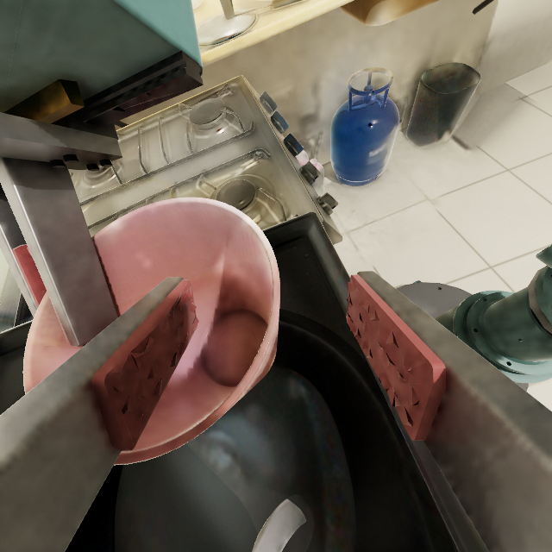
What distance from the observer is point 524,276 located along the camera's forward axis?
1053 millimetres

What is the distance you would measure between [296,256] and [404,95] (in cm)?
166.6

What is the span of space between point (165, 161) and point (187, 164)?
0.203 ft

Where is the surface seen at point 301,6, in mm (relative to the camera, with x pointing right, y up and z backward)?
(59, 628, -548)

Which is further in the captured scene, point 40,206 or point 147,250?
point 147,250

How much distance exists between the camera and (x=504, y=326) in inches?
13.81

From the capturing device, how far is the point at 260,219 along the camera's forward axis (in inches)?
15.40

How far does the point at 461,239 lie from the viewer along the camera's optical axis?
1181 millimetres

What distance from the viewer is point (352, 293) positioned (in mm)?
71

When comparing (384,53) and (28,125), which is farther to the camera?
(384,53)

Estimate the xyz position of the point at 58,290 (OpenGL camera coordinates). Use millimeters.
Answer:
(-79, -5, -86)

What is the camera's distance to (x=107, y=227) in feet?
0.34

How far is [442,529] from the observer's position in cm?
18.4

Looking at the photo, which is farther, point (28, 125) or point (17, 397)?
point (17, 397)

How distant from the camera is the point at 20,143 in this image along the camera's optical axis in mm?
65

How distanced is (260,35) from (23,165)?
678 mm

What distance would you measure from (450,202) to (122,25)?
5.290ft

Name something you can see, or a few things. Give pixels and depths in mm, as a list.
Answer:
- black bin (423, 129): 1387 mm
- black sink basin (358, 412): 279 mm
- white curved handle (267, 536): 306 mm
- blue gas bottle (366, 157): 1216 mm
